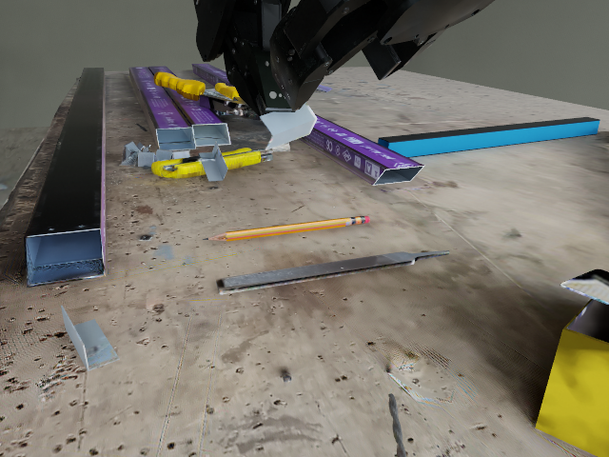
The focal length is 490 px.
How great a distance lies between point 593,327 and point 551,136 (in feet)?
2.056

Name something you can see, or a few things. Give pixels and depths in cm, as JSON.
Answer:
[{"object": "angle offcut", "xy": [284, 132], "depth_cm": 36.6}, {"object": "black metal profile", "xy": [75, 230], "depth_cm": 36.7}, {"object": "grey metal file", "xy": [292, 277], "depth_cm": 35.9}, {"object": "small silver metal bracket", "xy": [103, 354], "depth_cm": 27.8}, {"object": "purple metal profiles", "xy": [150, 96], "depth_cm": 94.6}, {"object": "grey metal offcut", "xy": [208, 162], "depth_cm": 58.4}]

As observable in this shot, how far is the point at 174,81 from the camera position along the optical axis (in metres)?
0.878

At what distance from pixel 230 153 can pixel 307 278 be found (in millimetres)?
312

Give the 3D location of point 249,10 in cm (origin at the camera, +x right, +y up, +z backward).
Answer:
(-4.5, 17.9, -40.5)

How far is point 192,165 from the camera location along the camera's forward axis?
1.891ft

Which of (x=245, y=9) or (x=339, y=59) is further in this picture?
(x=245, y=9)

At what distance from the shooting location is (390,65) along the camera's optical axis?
325 mm

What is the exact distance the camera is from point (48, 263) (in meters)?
0.376

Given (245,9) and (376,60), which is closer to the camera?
(376,60)

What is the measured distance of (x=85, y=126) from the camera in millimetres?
692

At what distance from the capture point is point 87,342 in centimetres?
28.8

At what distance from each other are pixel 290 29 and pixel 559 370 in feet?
0.670

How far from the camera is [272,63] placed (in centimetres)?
28.5

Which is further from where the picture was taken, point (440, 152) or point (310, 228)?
point (440, 152)

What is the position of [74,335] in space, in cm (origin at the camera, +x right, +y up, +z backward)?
(-12.8, -6.0, -27.5)

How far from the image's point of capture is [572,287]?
0.673 ft

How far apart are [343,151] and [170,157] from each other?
0.222m
